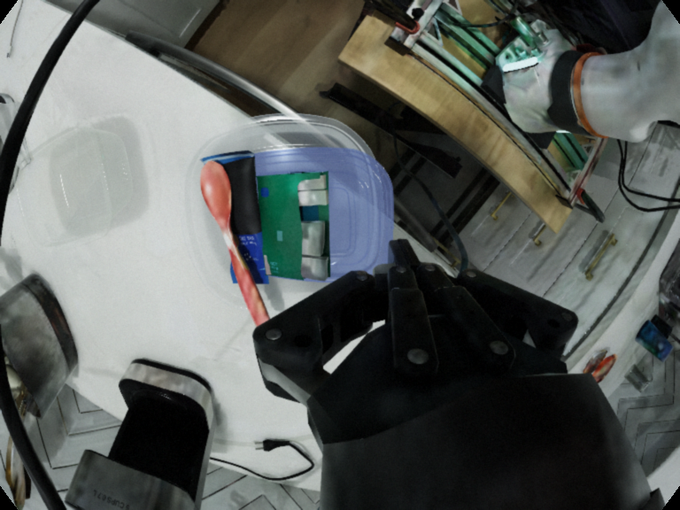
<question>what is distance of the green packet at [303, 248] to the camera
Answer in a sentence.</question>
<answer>Along the camera's viewing axis, the green packet at [303, 248] is 23.2cm out.</answer>
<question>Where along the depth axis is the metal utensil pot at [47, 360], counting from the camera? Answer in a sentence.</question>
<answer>In this image, the depth of the metal utensil pot at [47, 360] is roughly 23.1cm.</answer>
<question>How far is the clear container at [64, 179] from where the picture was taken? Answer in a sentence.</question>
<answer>The depth of the clear container at [64, 179] is 21.5cm.</answer>
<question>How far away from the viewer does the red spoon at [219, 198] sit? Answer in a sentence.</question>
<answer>From the lens, the red spoon at [219, 198] is about 21.7cm away.</answer>
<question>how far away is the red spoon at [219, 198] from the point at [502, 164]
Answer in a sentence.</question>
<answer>A string stretched from the point at [502, 164] to the red spoon at [219, 198] would measure 48.9cm.</answer>
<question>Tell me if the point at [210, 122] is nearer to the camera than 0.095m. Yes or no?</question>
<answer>no</answer>
